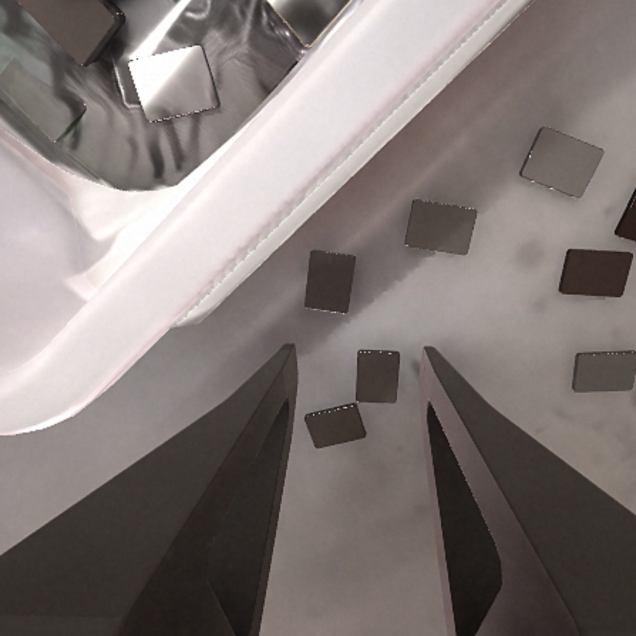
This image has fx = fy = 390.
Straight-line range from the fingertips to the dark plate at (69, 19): 10 centimeters.
